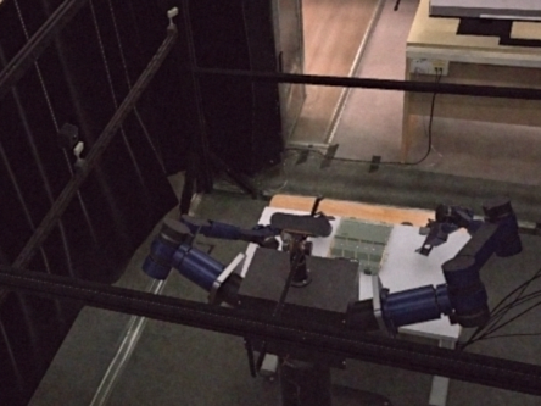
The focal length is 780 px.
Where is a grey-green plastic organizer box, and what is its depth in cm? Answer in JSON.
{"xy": [372, 242], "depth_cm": 287.2}
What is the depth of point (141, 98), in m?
3.88
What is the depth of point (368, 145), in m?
4.38
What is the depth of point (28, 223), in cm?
304.0
